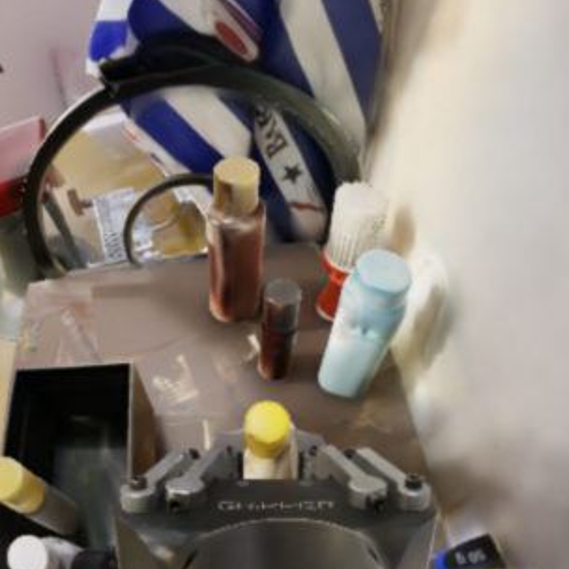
what is distance of the point at <49, 188> to the camera
Report lengths in mm. Around 1136 mm.
Check: the reddish-brown bottle seen at <229, 238> nearer than 150 mm to camera? Reply YES or NO. NO.
What's the camera's distance to the light blue bottle seen at <345, 356>, in mm? Around 366 mm.
distance camera the point at <92, 502>
Report lengths in mm. Around 319 mm.
How far into the scene is the point at <259, 32>, counting from the camera, in mm? Around 344 mm.
Distance from the reddish-brown bottle seen at <229, 238> to the light blue bottle seen at <345, 356>, in mm? Around 143 mm.
the point at <165, 40> vs the point at <195, 315>, which is further away The point at <195, 315>.
Is the camera closer to the point at <57, 175> than to the point at <150, 122>? Reply YES or NO. NO.
